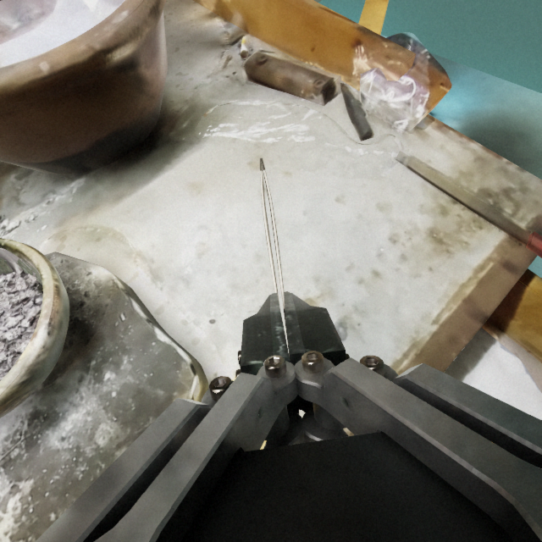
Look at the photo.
The spot at x=52, y=350 is how far from the camera in cm?
Answer: roughly 13.8 cm
Determine the distance from the clear plastic sheet @ x=333, y=153 to the spot at x=59, y=412. Answer in cm.
Answer: roughly 26.6 cm
How far into the scene is the dark brown metal block @ x=299, y=75, counting from the camera in cm?
Answer: roughly 29.0 cm
What's the distance to the ceramic bowl @ x=50, y=351 from the camera position in cm?
Answer: roughly 13.7 cm
In this picture, how far from the camera is the clear plastic sheet @ x=333, y=153 in cm?
Answer: roughly 25.6 cm
Would you say the red handled file @ x=512, y=231 lies more than 10 cm from where the camera is?
Answer: yes
